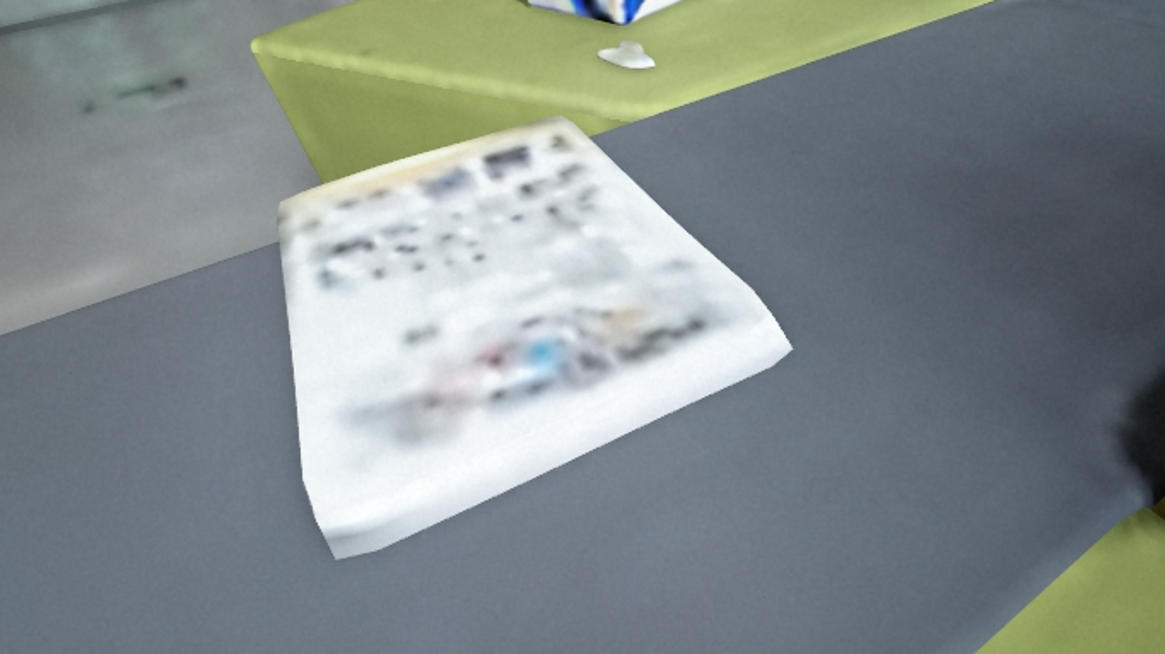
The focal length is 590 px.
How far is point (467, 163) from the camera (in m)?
0.479
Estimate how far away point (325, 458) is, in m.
0.276
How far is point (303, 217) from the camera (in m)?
0.438
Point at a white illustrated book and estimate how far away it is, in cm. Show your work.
Position in the image: (530, 309)
Edges: (295, 391), (670, 217)
Apparent size = √((670 - 295)² + (391 - 217)²) = 413 px
True size ≈ 24.6 cm
Depth = focal length · true size / apparent size = 590 · 24.6 / 413 = 35.1 cm
